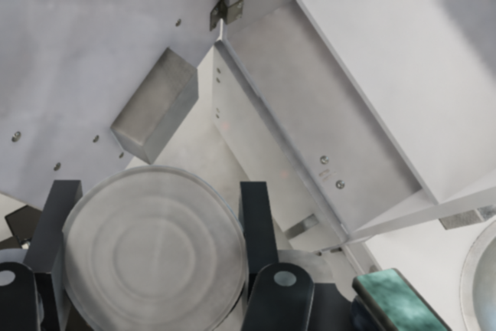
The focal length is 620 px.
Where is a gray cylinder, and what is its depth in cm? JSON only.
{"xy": [122, 276], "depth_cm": 14.5}
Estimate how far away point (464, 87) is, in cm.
40.2
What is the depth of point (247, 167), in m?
0.919
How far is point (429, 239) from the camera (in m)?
0.540
